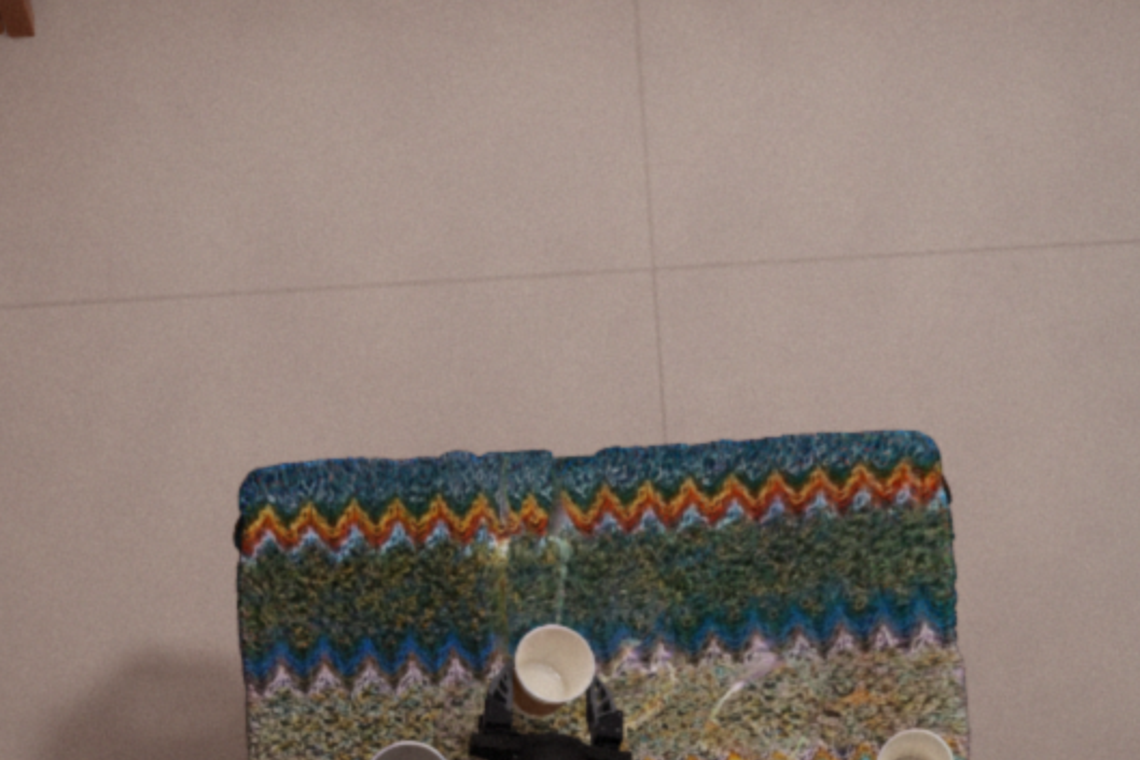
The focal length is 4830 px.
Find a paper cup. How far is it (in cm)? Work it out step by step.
Position in the image: (561, 666)
Endpoints: (553, 624), (553, 712)
Size in the image = 712 - 624 = 88 px
Actual size ~ 8.2 cm
Distance = focal length * actual size / size in the image = 4830 * 8.2 / 88 = 450.1 cm
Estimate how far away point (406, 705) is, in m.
4.626
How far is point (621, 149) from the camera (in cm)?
550.3
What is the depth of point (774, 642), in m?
4.650
